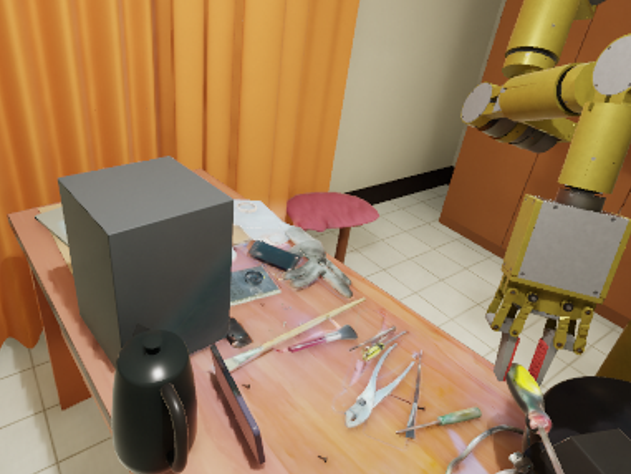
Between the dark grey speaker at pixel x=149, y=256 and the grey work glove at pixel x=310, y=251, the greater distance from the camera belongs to the grey work glove.
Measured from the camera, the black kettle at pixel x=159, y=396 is 52 centimetres away.
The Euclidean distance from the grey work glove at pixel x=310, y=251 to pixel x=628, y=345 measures 60 centimetres.
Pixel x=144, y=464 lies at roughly 56 centimetres from the camera.
